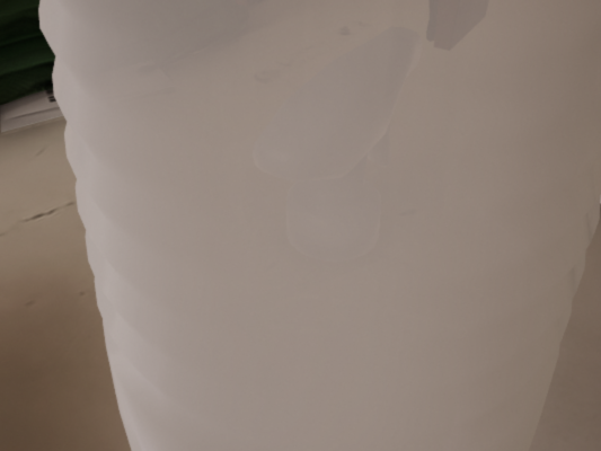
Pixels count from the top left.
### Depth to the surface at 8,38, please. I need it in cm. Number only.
31.6

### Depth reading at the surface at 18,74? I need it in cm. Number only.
32.0

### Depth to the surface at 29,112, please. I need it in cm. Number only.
31.6

